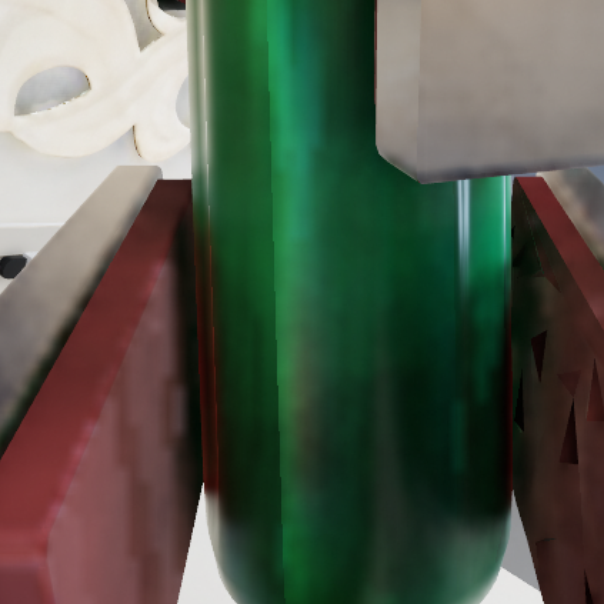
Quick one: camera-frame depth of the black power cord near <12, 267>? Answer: Approximately 143.6 centimetres.
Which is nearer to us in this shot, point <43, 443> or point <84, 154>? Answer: Point <43, 443>.
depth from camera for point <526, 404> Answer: Approximately 6.4 centimetres.
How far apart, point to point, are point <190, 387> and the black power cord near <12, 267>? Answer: Approximately 143.6 centimetres.
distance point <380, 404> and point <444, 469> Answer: Approximately 0.7 centimetres.
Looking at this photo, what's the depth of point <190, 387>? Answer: Approximately 6.6 centimetres.
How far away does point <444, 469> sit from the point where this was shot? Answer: Approximately 5.8 centimetres.
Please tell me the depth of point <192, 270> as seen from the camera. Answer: Approximately 6.7 centimetres.
